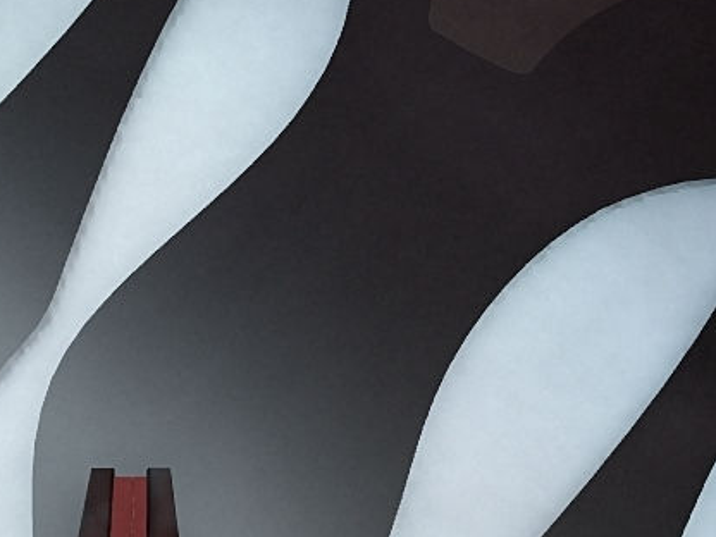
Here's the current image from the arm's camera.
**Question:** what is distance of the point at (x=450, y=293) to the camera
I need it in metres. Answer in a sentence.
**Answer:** The point at (x=450, y=293) sits about 0.211 m away.

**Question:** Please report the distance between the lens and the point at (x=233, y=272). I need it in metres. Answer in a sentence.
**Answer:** The point at (x=233, y=272) sits about 0.203 m away.

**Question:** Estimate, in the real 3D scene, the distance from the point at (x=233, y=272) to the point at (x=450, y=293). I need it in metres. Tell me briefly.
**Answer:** Around 0.044 m, point to point.

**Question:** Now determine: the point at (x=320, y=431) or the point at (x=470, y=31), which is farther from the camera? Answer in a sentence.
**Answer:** The farther one is the point at (x=470, y=31).

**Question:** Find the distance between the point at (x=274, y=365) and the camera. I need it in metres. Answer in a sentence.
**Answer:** I'd estimate 0.197 m.

